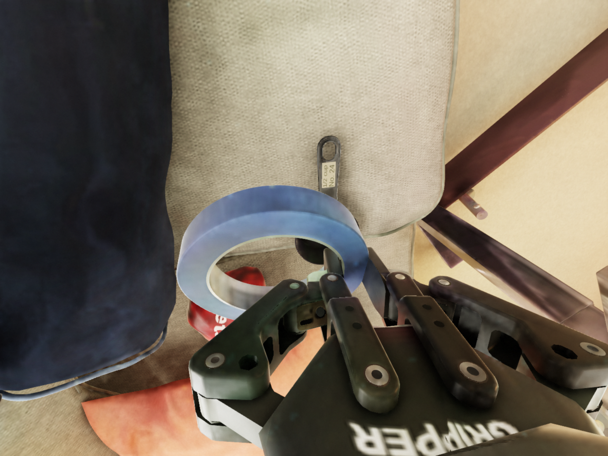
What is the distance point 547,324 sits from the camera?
0.301ft

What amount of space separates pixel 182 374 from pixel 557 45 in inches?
48.23

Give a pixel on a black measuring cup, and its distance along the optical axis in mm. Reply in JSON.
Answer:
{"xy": [327, 169], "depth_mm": 280}

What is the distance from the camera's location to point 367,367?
0.229 feet

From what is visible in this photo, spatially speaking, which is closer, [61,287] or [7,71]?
[7,71]

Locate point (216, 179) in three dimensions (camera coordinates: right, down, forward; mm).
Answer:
(-102, -57, 306)

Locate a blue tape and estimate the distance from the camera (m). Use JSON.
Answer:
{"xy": [307, 207], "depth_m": 0.121}

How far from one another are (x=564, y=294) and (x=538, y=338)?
0.473 meters

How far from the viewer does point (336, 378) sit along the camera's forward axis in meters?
0.075

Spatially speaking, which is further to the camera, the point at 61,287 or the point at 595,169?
the point at 595,169

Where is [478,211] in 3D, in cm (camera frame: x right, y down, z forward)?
(47.1, -4.4, 70.6)

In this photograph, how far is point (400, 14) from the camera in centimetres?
24.9

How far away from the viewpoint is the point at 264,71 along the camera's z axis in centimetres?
25.5

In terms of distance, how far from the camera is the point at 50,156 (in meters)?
0.155

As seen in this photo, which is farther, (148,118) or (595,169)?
(595,169)

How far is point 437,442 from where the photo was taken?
0.058 m

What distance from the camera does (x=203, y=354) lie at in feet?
0.261

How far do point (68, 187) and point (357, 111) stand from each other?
0.255 m
